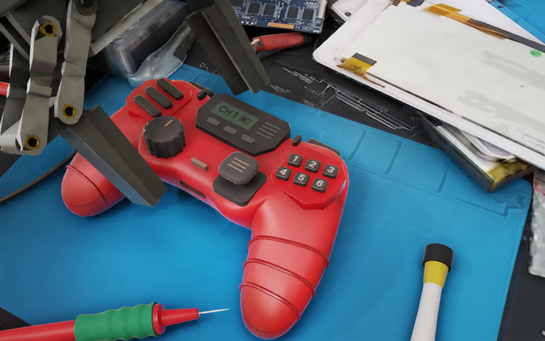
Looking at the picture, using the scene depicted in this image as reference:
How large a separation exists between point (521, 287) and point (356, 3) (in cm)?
24.2

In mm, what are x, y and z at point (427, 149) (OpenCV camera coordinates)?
(99, -14, 318)

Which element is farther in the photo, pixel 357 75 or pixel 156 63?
pixel 156 63

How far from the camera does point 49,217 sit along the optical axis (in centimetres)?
30.2

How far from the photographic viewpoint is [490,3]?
1.279 ft

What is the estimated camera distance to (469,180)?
302 mm

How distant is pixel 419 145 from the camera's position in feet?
1.050

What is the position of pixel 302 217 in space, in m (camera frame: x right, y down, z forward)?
(0.015, 0.023, 0.244)

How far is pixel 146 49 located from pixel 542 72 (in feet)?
0.907

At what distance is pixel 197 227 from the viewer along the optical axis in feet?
0.960

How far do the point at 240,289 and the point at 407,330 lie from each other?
87 millimetres

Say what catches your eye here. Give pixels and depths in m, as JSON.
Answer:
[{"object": "rectangular box", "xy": [496, 174], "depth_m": 0.287}, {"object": "red game controller", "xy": [259, 154], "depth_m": 0.266}, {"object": "black cord", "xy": [61, 165], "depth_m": 0.318}]

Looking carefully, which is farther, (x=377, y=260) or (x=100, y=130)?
(x=377, y=260)

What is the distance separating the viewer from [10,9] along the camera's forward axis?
196mm

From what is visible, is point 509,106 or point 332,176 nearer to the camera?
point 332,176

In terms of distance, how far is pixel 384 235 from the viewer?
0.283 m

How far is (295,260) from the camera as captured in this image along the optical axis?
23.9cm
